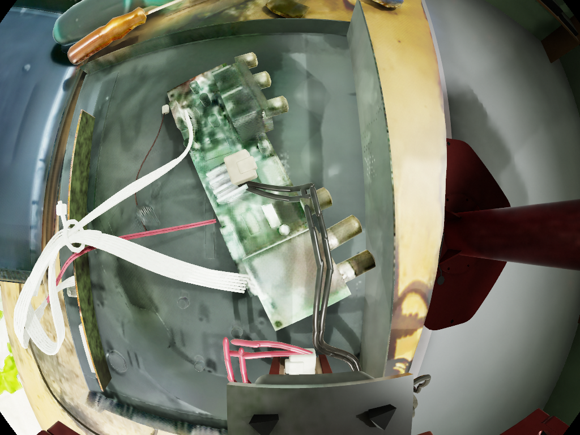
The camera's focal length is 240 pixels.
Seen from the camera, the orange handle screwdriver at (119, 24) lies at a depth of 106 millimeters.
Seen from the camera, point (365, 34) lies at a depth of 95 millimeters.
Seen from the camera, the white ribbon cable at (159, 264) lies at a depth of 74 millimeters.
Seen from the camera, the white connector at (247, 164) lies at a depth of 103 millimeters.
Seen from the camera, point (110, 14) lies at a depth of 100 millimeters.
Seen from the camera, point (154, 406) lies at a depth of 115 millimeters.
